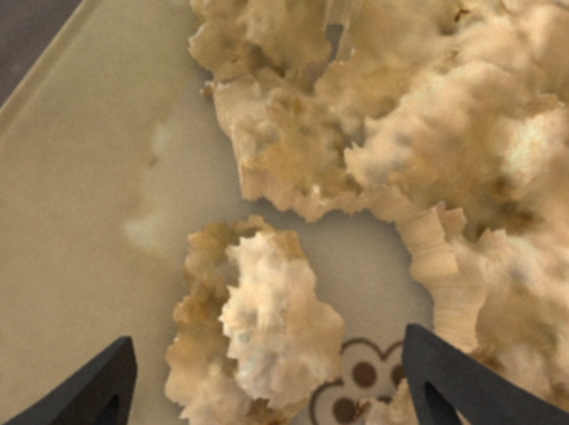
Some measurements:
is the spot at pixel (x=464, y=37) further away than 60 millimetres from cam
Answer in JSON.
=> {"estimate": true}
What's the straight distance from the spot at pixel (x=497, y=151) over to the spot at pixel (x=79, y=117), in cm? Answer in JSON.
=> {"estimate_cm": 18.0}
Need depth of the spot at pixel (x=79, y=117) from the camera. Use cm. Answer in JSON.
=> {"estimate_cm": 17.6}
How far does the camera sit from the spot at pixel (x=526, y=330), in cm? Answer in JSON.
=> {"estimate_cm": 13.9}
